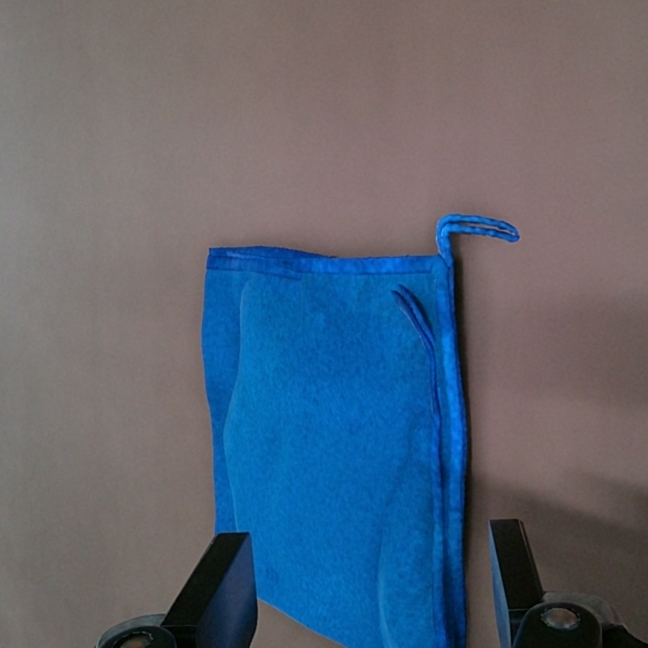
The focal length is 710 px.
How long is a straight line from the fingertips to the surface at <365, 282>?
~120mm
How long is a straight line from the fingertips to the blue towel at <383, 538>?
~108mm
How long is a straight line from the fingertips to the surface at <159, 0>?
~307mm
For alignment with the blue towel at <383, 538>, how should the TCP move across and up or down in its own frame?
left: 4mm, down: 40mm
